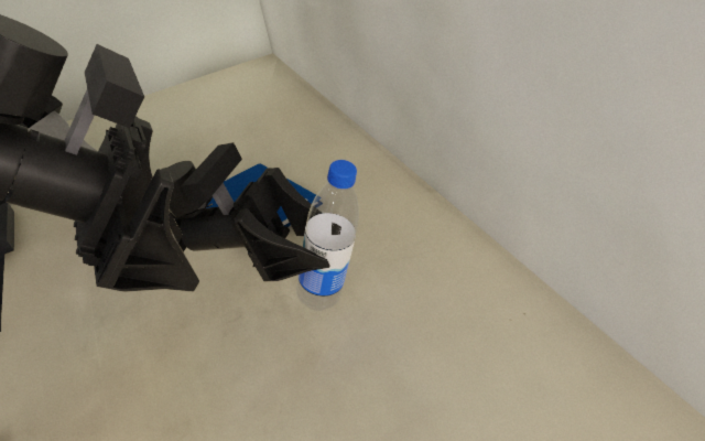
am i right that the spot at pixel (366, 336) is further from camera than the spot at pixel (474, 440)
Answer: yes
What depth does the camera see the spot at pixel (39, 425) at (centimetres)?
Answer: about 66.3 cm
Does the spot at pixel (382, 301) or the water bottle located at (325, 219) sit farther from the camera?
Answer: the spot at pixel (382, 301)
